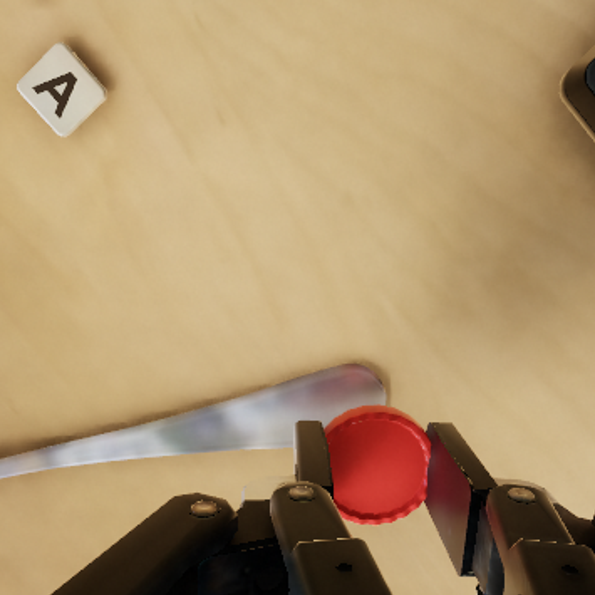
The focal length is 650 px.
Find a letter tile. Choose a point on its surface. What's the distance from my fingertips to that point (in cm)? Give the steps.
Where the fingertips would meet: at (371, 455), depth ≈ 17.1 cm
Letter tile: at (51, 79), depth ≈ 18.2 cm
Forward = object depth − fingertip depth = 18.2 − 17.1 = 1.1 cm
Right of the fingertips ≈ -8.8 cm
Down from the fingertips ≈ -10.3 cm
Distance = √(forward² + right² + down²) = √(1.1² + (-8.8)² + (-10.3)²) = 13.6 cm
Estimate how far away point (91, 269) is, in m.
0.201
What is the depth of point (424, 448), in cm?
16.5
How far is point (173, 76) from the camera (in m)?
0.187
